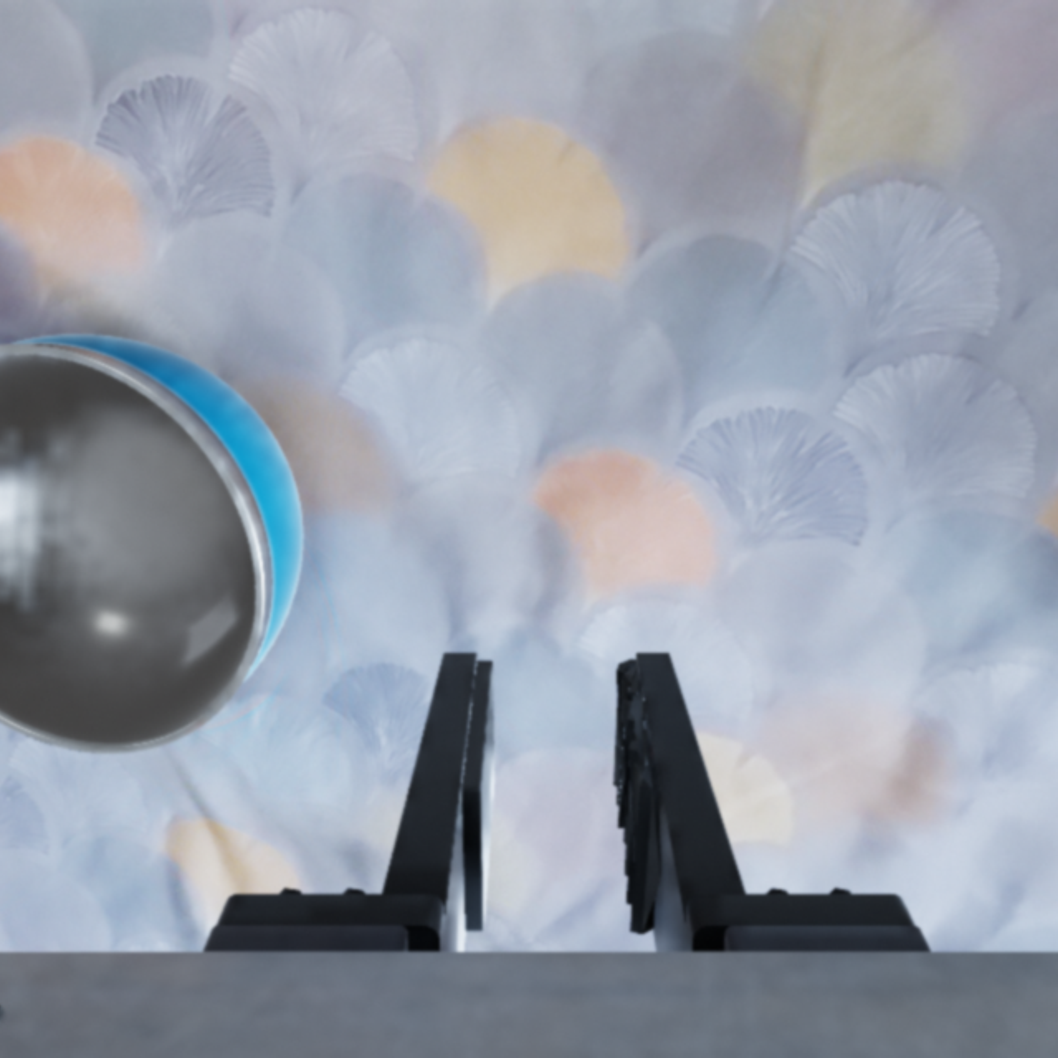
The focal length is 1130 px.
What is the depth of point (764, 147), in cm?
30.6
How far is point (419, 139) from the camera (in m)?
0.323
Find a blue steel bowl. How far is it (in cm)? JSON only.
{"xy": [57, 581], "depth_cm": 37.4}
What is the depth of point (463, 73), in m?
0.315
